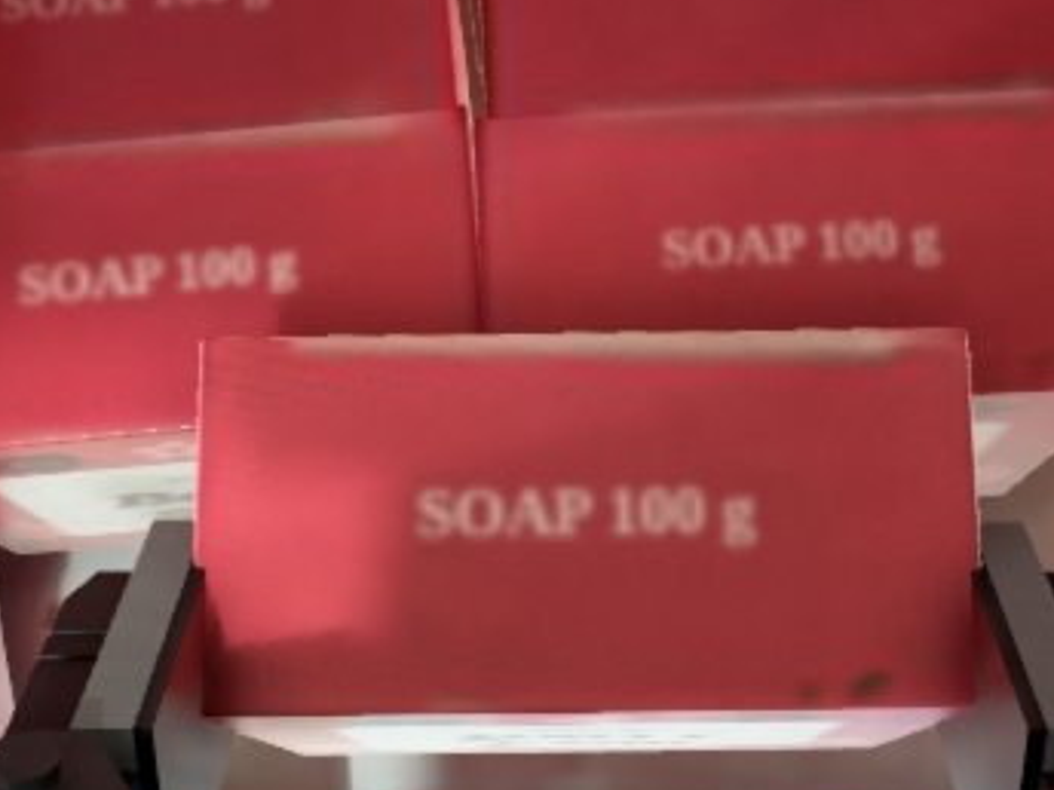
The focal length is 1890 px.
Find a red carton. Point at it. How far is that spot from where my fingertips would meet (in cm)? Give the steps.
Where the fingertips would meet: at (586, 598), depth: about 18.8 cm
Red carton: at (553, 534), depth: about 17.2 cm
Ahead = object depth - fingertip depth = 17.2 - 18.8 = -1.6 cm
Right of the fingertips: about -0.3 cm
Down from the fingertips: about -0.7 cm
Straight-line distance = sqrt(ahead^2 + right^2 + down^2) = sqrt((-1.6)^2 + (-0.3)^2 + (-0.7)^2) = 1.8 cm
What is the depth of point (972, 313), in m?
0.21
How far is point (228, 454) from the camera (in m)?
0.17
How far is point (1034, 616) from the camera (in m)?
0.16
